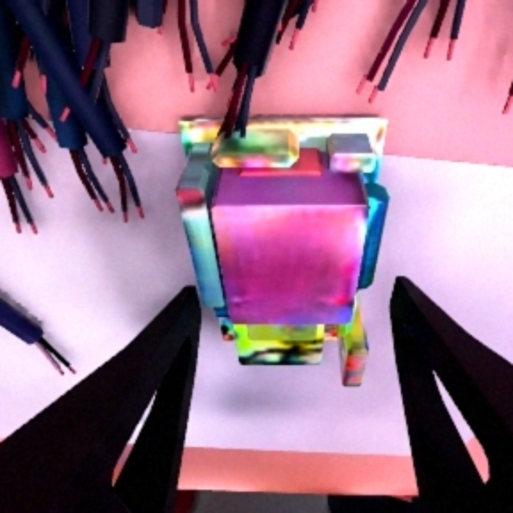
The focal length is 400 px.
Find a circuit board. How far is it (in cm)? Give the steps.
Position in the image: (266, 269)
Endpoints: (190, 252), (378, 252)
Size in the image = 378 − 190 = 188 px
Actual size ≈ 4.9 cm
Distance = focal length × actual size ÷ size in the image = 400 × 4.9 ÷ 188 = 10.4 cm
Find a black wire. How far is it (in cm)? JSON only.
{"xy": [373, 73], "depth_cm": 8.5}
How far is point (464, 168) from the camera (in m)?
0.107
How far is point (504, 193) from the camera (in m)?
0.113
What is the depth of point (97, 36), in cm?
7.6
